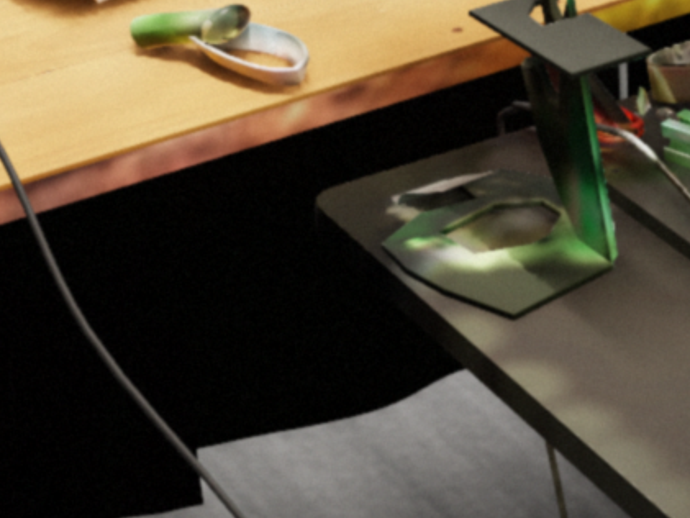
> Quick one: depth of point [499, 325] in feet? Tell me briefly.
Maybe 4.8 ft.
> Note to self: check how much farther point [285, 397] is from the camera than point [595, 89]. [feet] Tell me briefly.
It's 4.2 ft deeper.
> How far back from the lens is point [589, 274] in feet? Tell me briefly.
Roughly 4.9 ft.
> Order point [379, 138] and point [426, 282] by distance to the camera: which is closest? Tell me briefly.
Point [426, 282].
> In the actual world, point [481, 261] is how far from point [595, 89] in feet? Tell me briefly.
approx 0.6 ft
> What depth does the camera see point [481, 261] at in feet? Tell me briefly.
About 5.0 ft.
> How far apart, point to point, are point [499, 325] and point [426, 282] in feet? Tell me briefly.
About 0.2 ft.
